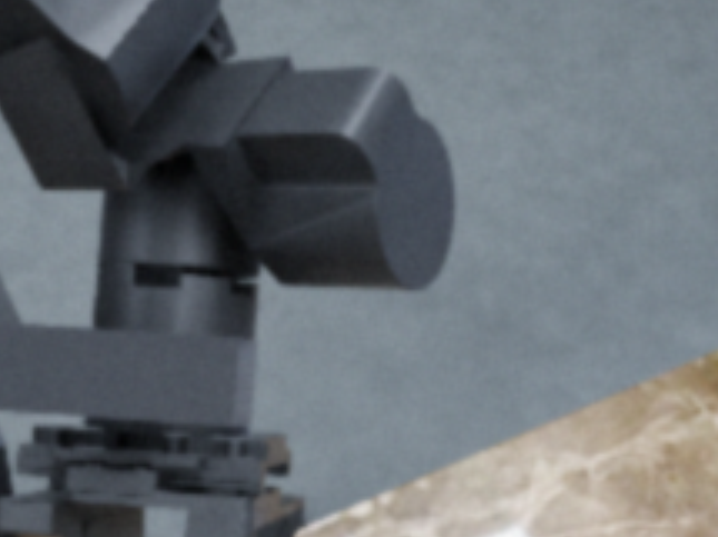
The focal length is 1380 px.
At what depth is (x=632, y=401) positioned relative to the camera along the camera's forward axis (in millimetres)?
734

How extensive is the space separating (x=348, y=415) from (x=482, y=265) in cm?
30.9

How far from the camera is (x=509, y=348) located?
171.5 centimetres

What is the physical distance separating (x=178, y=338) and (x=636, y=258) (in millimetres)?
1516

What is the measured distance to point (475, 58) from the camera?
82.28 inches

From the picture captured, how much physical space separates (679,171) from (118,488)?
5.370 feet

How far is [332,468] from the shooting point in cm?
156.9

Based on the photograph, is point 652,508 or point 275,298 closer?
point 652,508

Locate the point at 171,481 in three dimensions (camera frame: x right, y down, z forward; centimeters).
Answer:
(-6.0, 6.8, 43.9)

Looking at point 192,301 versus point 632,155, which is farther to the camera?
point 632,155

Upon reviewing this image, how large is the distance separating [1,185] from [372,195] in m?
1.47

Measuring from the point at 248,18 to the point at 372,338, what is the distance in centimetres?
63.5

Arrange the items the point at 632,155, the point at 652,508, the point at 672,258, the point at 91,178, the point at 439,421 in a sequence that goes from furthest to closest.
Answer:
1. the point at 632,155
2. the point at 672,258
3. the point at 439,421
4. the point at 652,508
5. the point at 91,178

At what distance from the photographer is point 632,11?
2211 millimetres

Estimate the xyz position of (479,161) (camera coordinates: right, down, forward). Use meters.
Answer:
(0.169, -0.150, 1.937)

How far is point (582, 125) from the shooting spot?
79.26 inches

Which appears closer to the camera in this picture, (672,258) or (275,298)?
(275,298)

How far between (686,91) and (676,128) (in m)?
0.09

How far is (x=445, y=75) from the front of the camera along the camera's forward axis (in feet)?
6.75

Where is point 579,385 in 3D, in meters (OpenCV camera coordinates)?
(0.272, 0.144, 1.687)

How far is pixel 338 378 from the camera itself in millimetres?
1656

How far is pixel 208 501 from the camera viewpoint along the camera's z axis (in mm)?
430

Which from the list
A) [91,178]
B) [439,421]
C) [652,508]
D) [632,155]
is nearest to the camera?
[91,178]
